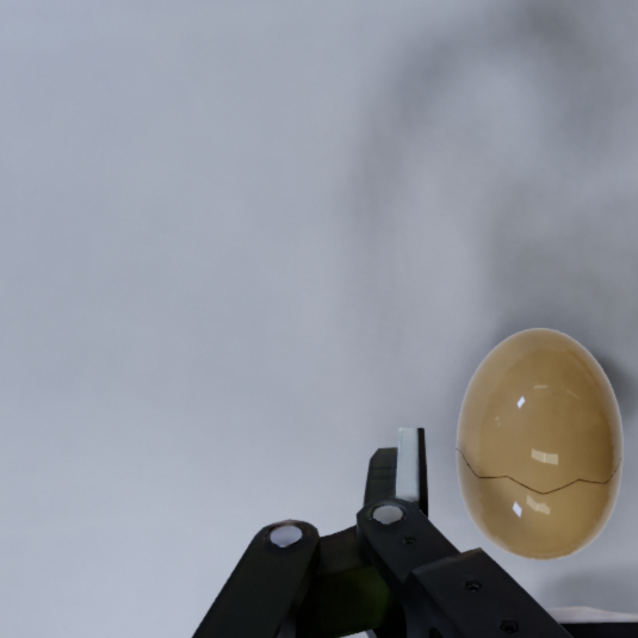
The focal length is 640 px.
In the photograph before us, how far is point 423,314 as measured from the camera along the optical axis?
186 mm

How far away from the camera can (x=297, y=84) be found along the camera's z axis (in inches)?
6.86

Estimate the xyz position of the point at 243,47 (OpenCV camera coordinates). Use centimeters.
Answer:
(-1.9, -7.2, 17.4)

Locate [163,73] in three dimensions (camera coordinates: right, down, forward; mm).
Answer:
(-40, -66, 179)

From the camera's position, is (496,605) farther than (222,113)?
No

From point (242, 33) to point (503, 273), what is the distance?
0.316ft

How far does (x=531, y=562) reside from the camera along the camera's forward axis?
203 mm

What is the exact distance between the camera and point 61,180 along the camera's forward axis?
0.191m

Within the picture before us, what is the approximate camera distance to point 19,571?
0.229 m

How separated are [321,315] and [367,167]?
0.045 m

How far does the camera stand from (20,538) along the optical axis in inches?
8.88

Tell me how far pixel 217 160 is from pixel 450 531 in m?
0.135

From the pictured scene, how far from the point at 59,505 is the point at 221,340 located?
80 mm

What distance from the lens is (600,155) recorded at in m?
0.167

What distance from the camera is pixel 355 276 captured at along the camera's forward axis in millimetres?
186
